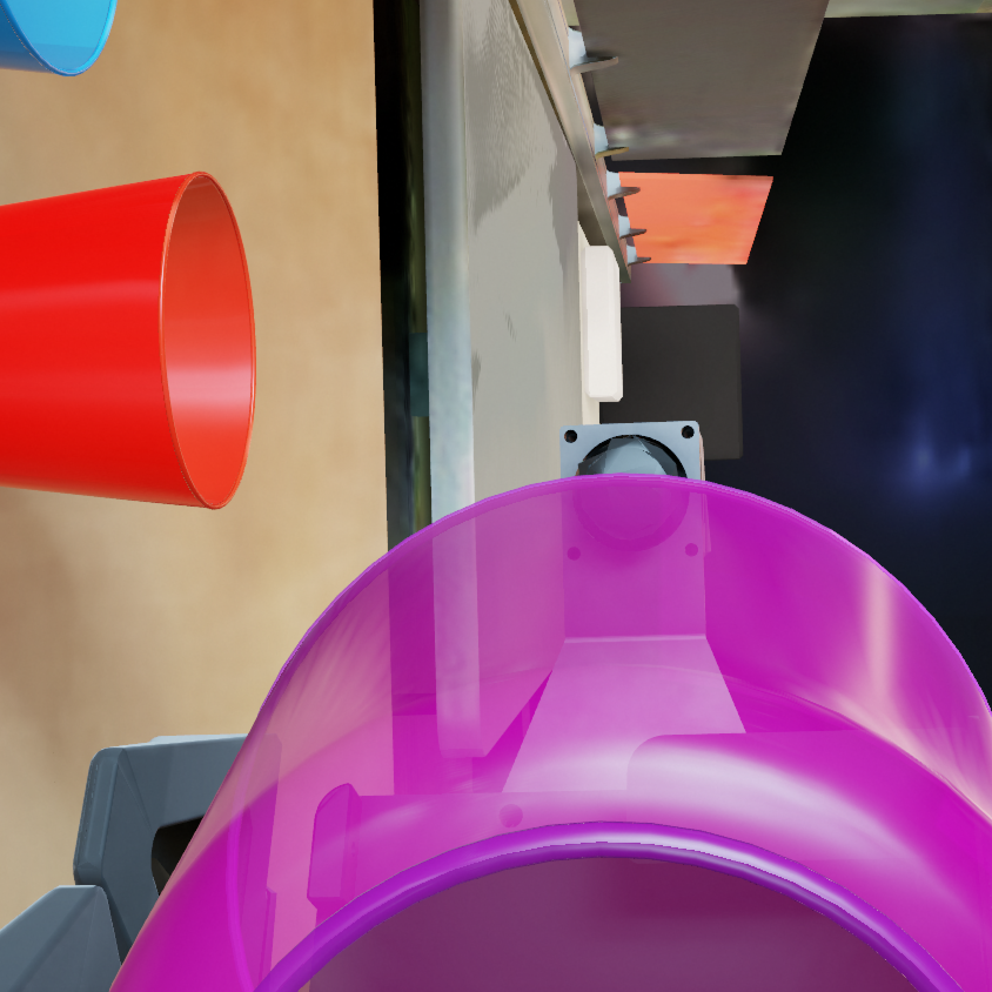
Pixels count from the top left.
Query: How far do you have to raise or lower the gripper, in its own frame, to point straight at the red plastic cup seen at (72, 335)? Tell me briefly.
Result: It's 7.1 cm down in the gripper's frame.
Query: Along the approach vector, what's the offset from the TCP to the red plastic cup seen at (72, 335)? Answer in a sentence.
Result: The forward distance from the fingertips along the gripper's pointing direction to the red plastic cup seen at (72, 335) is 24.6 cm.
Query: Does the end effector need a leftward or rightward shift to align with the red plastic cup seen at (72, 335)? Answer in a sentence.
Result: For alignment with the red plastic cup seen at (72, 335), the direction of travel is left.
